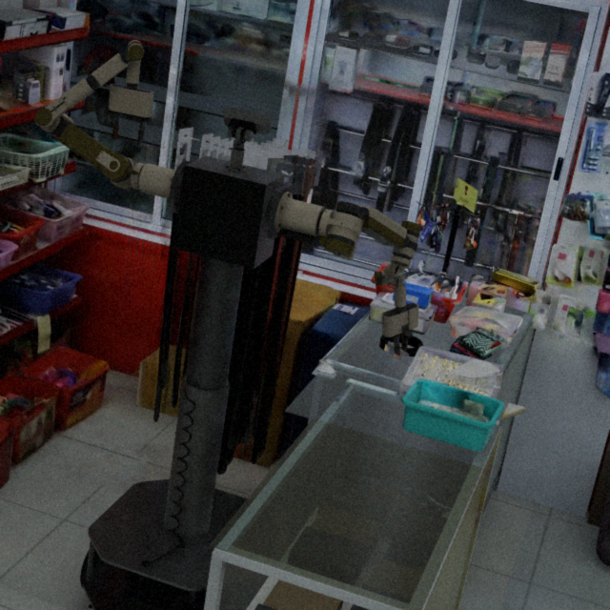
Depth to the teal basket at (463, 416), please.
about 12.5 ft
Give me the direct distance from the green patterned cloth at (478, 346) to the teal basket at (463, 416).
about 2.0 ft
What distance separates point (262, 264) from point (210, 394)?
about 2.3 ft
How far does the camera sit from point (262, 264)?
about 14.0 ft
